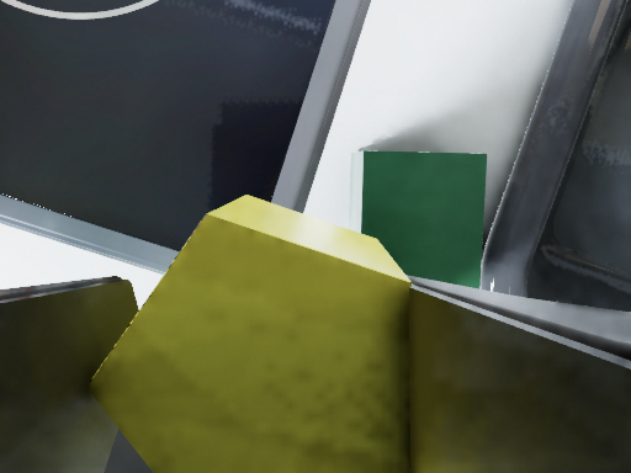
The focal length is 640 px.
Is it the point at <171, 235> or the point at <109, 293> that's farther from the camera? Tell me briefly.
Probably the point at <171, 235>.

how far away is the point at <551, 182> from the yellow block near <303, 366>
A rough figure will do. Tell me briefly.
Around 12 centimeters.

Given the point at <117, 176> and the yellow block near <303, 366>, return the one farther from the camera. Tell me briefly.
Looks like the point at <117, 176>.

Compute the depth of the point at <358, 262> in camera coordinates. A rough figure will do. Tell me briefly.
7 centimeters.

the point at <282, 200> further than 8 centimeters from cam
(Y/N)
Y

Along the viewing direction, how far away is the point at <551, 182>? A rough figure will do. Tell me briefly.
17 centimeters.

